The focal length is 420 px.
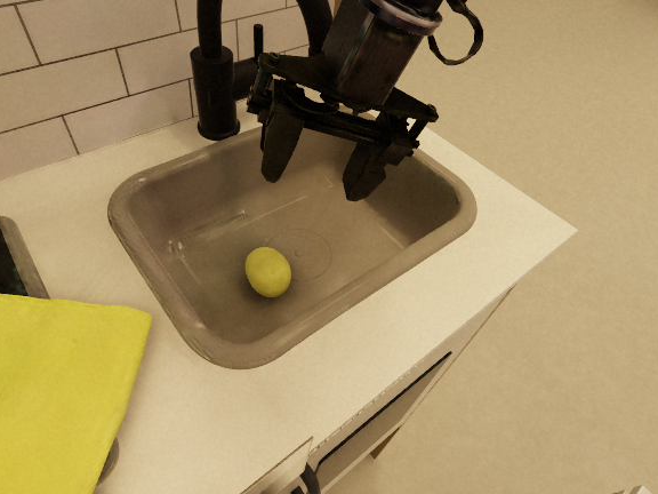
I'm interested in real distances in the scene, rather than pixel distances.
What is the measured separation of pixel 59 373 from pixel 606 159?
1857 millimetres

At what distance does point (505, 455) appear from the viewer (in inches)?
34.52

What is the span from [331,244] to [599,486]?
0.87 m

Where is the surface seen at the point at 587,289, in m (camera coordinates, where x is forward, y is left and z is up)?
(1.189, -0.706, -0.118)

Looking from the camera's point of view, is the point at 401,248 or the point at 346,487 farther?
the point at 346,487

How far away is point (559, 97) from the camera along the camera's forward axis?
1.87 meters

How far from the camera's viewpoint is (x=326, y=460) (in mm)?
326

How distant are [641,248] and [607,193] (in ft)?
0.79

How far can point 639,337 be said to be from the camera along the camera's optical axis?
110.6 cm

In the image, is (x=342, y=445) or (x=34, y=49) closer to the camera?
(x=34, y=49)

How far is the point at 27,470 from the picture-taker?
171 millimetres

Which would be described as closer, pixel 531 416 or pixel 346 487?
pixel 346 487

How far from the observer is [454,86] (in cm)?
184.4

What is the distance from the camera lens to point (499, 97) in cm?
182.0

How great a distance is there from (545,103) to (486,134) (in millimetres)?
416

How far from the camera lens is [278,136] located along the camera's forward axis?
0.21 meters

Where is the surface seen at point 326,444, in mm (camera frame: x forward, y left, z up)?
(288, 3, -136)

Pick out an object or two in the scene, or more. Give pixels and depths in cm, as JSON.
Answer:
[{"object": "yellow potato", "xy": [270, 281], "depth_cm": 30.7}]
